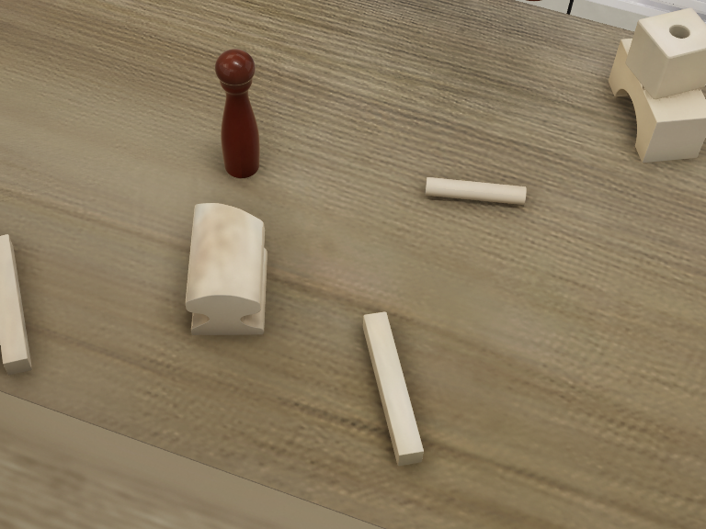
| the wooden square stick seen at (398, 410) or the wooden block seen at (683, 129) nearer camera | The wooden square stick. |
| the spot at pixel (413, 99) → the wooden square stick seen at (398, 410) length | 19 cm. |
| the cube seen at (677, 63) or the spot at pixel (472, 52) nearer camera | The cube seen at (677, 63). |
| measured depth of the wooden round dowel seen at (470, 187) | 52 cm. |
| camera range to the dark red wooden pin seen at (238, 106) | 49 cm. |
